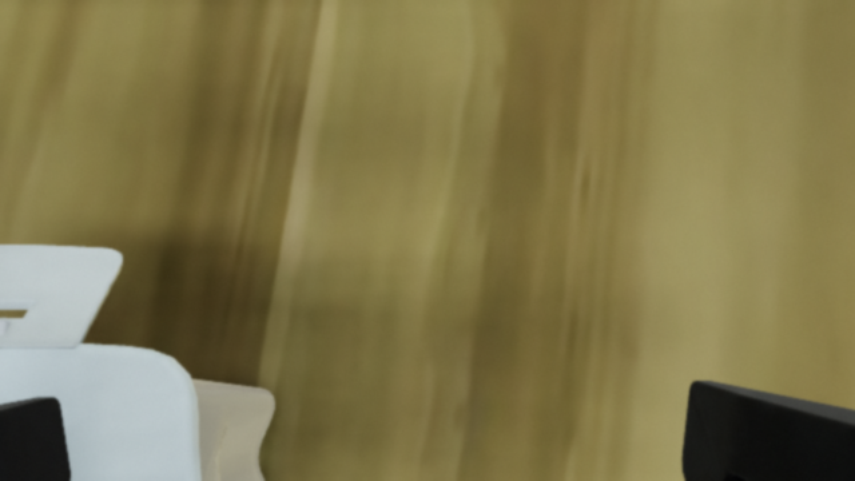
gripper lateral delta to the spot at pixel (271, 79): 2 inches left
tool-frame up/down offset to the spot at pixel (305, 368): 3 inches down
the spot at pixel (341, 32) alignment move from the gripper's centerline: 1 inch left, 2 inches up
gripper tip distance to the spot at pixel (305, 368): 8 inches
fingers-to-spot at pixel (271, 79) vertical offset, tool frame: 1 inch up
